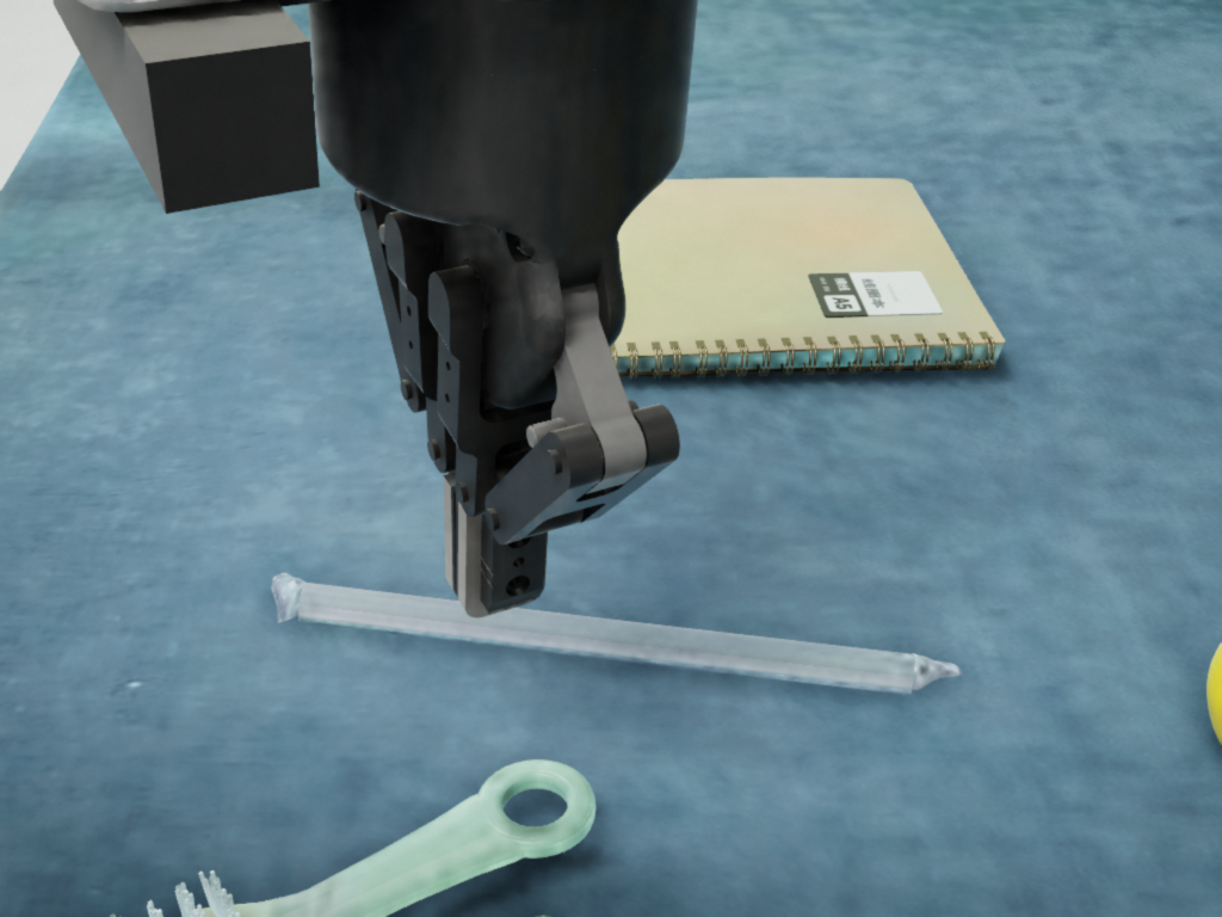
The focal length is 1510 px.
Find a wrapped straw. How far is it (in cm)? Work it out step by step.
Pixel: (323, 609)
Edges: (274, 597), (959, 675)
Size in pixels = sqrt((959 - 274)^2 + (675 - 597)^2) = 689 px
Physical size ≈ 21.5 cm
Distance from the camera = focal length * physical size / size in pixels = 1510 * 21.5 / 689 = 47.1 cm
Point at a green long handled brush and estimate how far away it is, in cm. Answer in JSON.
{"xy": [383, 891], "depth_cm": 37.3}
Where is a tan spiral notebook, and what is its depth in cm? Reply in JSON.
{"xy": [746, 296], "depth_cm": 62.6}
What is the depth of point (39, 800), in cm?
41.6
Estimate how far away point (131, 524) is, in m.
0.508
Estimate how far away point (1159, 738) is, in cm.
45.9
